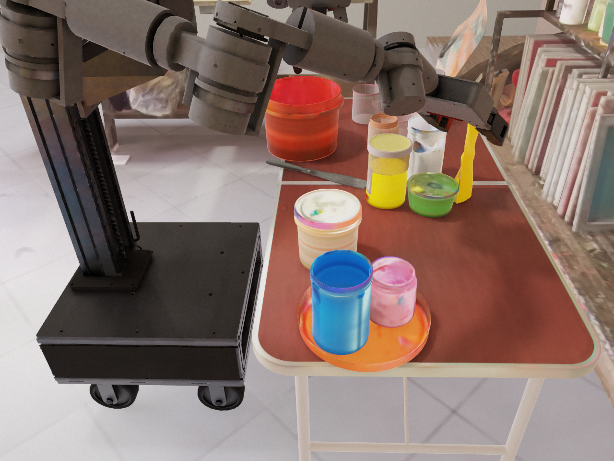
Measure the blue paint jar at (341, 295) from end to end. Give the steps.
Actual size ≈ 17.6 cm
Edge pixels: (341, 249), (341, 355)
Size in pixels = 355 - 249 = 106 px
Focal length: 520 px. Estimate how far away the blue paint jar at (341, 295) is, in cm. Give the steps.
Distance = focal length × actual size / size in pixels = 520 × 17.6 / 106 = 86.3 cm
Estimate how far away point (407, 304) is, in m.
0.89
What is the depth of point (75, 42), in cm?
71.3
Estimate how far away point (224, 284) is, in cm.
145.5
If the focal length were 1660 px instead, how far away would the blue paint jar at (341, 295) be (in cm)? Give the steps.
Distance = focal length × actual size / size in pixels = 1660 × 17.6 / 106 = 275.6 cm
